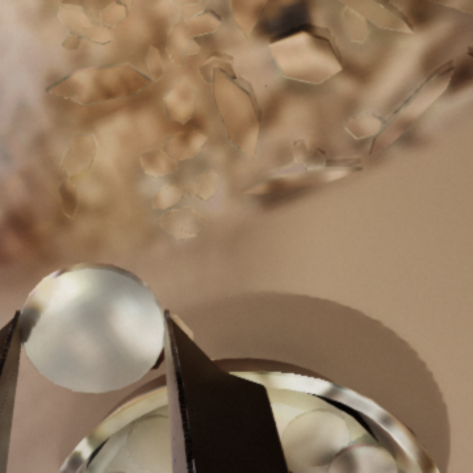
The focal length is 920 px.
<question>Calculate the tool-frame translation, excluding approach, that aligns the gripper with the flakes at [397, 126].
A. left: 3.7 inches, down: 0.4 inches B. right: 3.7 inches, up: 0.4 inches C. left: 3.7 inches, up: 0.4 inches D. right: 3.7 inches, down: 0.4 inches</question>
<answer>D.</answer>
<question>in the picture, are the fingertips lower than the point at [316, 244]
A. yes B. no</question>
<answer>A.</answer>
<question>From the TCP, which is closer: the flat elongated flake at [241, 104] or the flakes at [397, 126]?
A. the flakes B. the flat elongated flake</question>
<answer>B.</answer>
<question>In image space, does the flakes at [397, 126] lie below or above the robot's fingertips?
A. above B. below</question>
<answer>A.</answer>
